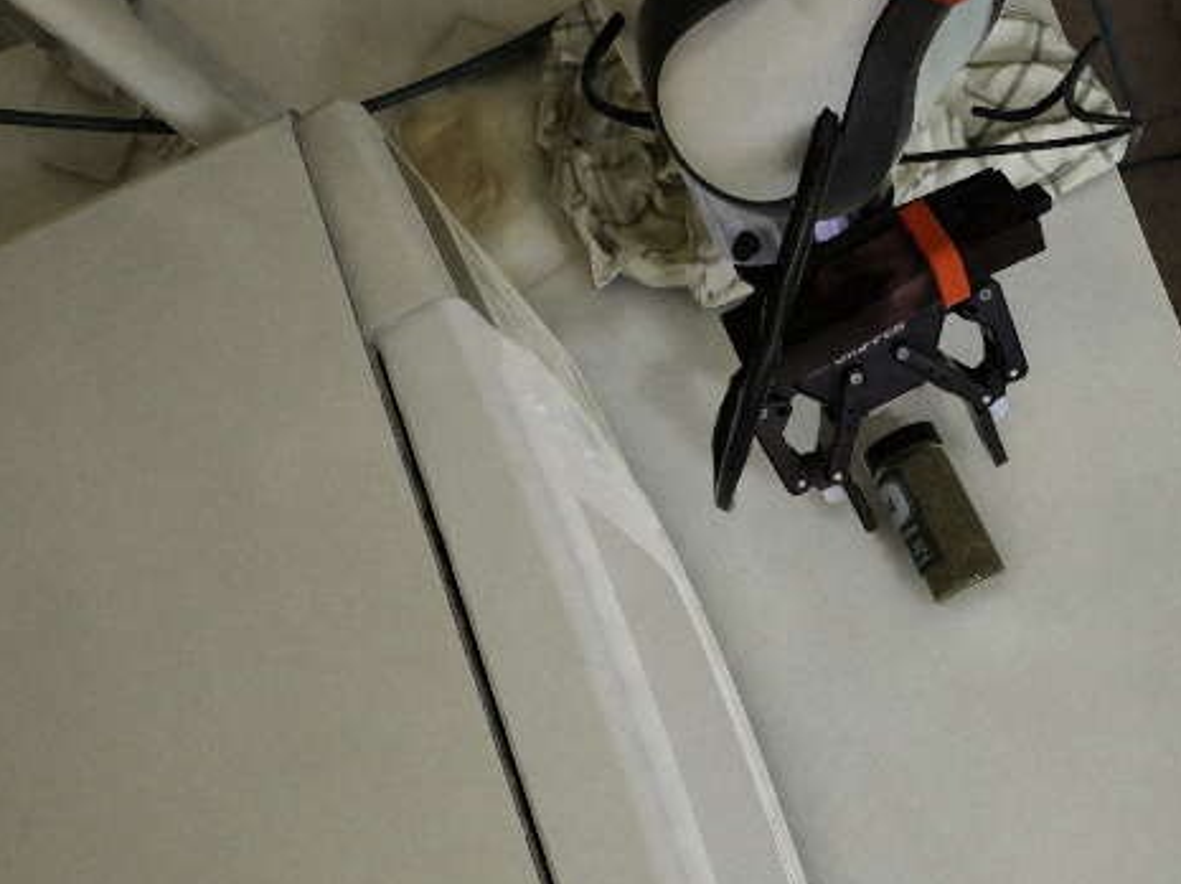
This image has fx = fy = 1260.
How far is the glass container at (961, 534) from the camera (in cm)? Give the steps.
Real size ~ 8.5 cm
Edge pixels: (904, 452), (975, 594)
Apparent size = sqrt((975 - 904)**2 + (594 - 452)**2) = 159 px
Depth = focal length * real size / apparent size = 1260 * 8.5 / 159 = 67.4 cm
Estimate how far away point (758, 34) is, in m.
0.386
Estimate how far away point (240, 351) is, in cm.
45.1
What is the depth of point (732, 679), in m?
0.704
